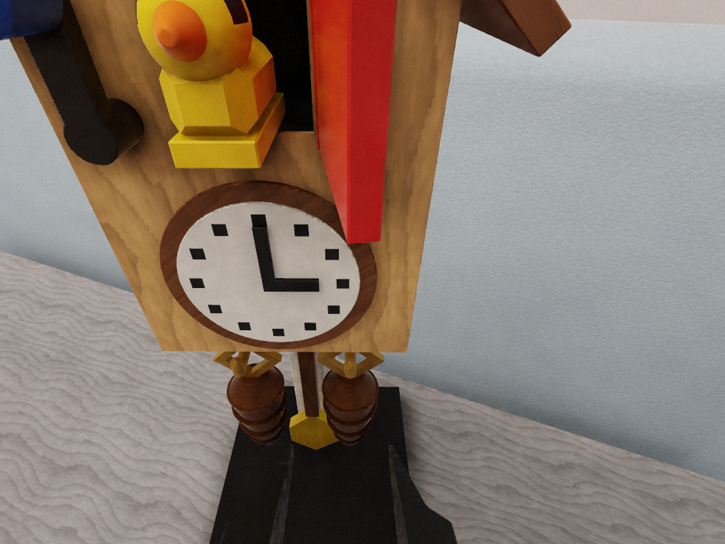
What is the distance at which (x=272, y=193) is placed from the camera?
2.81 inches

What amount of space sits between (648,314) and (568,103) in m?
0.180

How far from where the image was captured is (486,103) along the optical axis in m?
0.269

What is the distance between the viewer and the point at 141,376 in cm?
28.6

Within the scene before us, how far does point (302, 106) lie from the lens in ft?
0.257

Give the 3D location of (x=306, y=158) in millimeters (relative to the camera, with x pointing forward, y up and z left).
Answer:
(69, 21, 11)

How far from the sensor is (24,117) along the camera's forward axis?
17.62 inches

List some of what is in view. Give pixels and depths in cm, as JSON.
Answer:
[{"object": "weight", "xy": [352, 405], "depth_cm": 14.1}, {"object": "pendulum", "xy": [322, 435], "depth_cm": 20.1}]

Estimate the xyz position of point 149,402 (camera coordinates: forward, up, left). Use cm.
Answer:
(26.9, -9.7, 15.9)

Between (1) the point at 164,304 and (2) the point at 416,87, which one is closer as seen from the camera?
(2) the point at 416,87

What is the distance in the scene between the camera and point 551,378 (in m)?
0.368

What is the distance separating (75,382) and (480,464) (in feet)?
1.002

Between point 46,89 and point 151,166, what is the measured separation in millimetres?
19

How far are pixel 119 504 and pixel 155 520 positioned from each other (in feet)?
0.087

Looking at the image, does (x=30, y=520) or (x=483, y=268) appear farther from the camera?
(x=483, y=268)

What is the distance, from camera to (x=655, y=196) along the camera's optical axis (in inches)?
10.35

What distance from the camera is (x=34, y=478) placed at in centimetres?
22.6

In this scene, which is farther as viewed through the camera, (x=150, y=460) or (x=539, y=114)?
(x=539, y=114)
